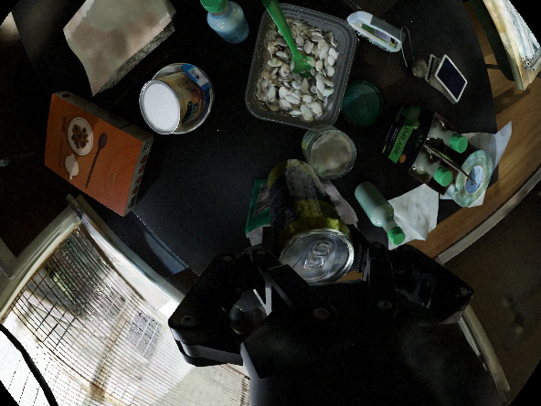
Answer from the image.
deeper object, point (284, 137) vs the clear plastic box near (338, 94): point (284, 137)
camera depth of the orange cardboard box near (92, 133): 31.8 cm
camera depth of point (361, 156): 40.4 cm
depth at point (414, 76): 31.3 cm
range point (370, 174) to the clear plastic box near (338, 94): 19.7 cm
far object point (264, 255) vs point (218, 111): point (218, 111)
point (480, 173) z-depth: 37.2 cm
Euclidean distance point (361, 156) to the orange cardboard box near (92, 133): 54.1 cm
